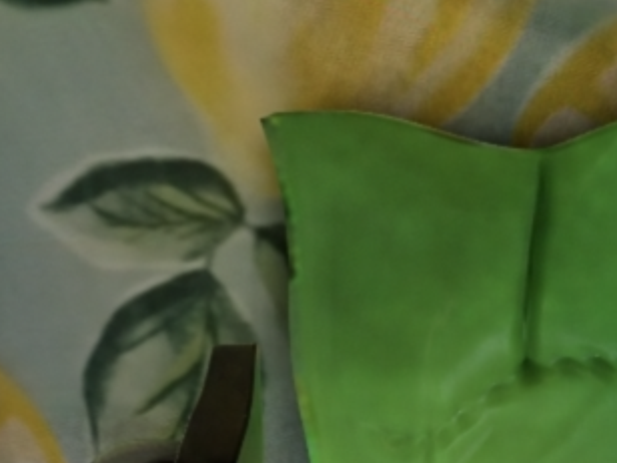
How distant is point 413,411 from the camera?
0.605 ft

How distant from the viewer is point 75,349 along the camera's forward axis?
0.204m

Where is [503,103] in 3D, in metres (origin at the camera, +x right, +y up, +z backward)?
(0.036, 0.024, -0.187)

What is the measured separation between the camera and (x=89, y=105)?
7.40 inches

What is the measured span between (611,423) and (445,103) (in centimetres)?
6.7

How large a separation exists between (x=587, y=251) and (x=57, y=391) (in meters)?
0.109

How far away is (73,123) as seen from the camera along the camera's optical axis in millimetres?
189

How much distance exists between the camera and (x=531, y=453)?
18.9cm

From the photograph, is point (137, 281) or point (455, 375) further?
point (137, 281)

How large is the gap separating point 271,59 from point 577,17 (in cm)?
5.5

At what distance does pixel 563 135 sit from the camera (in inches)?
7.42

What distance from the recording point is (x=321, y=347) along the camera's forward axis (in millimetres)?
193

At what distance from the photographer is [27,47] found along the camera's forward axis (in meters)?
0.184

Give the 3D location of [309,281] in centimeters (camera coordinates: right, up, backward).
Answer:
(0.0, -0.9, -19.0)

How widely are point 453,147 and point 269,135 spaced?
0.034 meters
